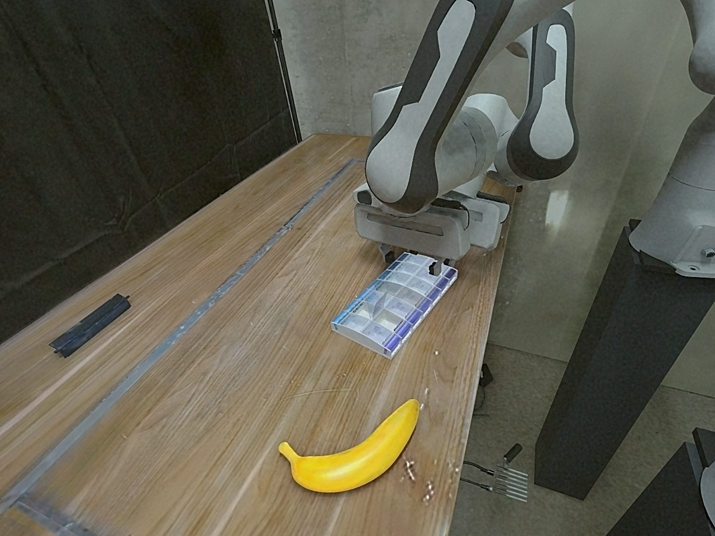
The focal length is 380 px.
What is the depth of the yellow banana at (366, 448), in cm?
41.6
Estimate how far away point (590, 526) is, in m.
1.12
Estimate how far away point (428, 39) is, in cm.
34.6
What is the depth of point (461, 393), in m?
0.50
